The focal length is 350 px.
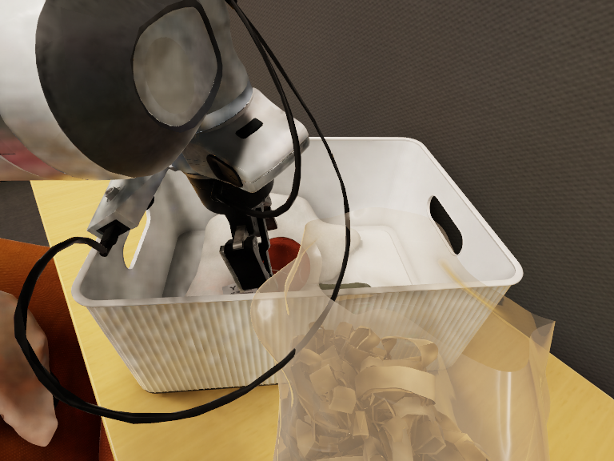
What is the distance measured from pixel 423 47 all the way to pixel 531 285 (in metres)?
0.36

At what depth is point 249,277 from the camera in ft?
1.10

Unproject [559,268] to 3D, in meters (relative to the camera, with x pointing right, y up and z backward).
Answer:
(0.320, -0.048, -0.448)

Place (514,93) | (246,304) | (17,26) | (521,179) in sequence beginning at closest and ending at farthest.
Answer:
(17,26), (246,304), (514,93), (521,179)

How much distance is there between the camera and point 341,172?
542mm

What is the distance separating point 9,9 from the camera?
130 mm

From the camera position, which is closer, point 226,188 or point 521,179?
point 226,188

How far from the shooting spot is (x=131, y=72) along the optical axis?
14.3cm

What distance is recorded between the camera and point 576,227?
415 mm

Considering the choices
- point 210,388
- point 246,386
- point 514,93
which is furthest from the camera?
point 514,93

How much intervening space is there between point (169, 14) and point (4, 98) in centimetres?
7.6

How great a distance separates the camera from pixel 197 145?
0.25 metres

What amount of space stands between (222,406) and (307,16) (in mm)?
649

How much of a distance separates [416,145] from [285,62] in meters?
0.39

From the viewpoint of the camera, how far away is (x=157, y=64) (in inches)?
6.17

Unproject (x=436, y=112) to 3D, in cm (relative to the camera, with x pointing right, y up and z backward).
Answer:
(19.0, 17.2, -51.7)

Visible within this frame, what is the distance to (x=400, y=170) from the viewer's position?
1.798ft

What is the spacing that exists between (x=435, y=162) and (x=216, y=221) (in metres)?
0.32

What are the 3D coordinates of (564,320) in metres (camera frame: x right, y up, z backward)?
(0.339, -0.118, -0.464)

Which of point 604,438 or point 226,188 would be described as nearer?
point 226,188

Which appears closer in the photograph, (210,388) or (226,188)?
(226,188)

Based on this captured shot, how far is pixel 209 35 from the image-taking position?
0.640 ft

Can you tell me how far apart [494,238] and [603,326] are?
0.721 ft
